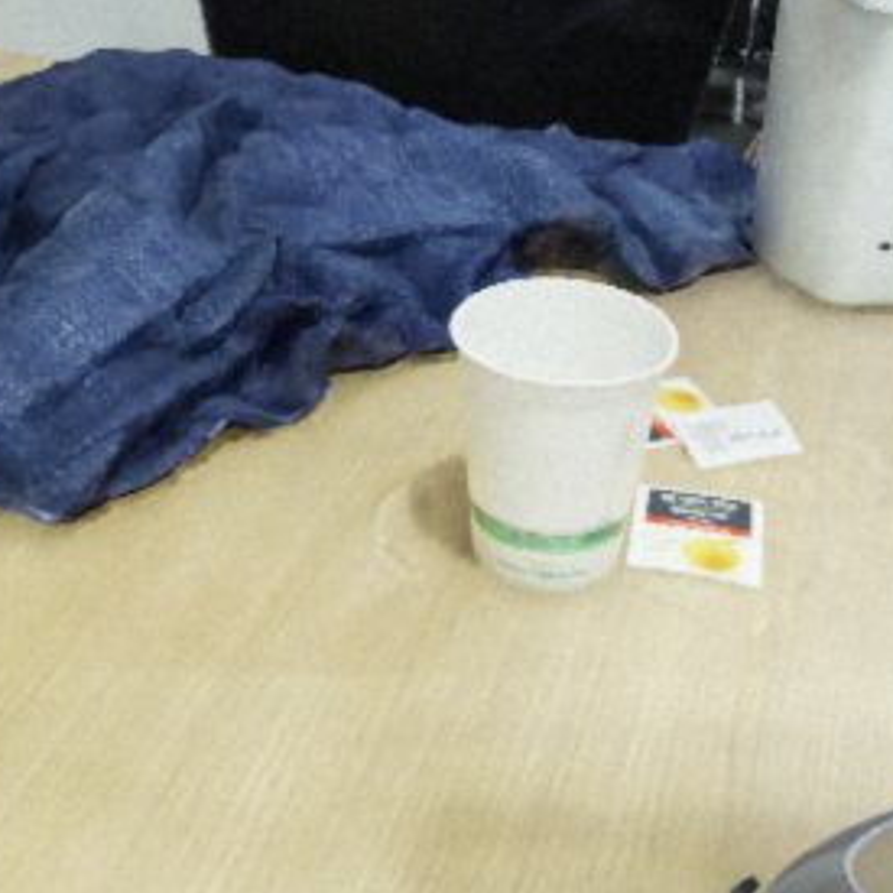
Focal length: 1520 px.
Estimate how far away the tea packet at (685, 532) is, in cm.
65.0
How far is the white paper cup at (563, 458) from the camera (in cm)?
63.0
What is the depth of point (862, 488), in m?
0.708
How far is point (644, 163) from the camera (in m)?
1.001
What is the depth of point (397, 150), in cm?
84.9
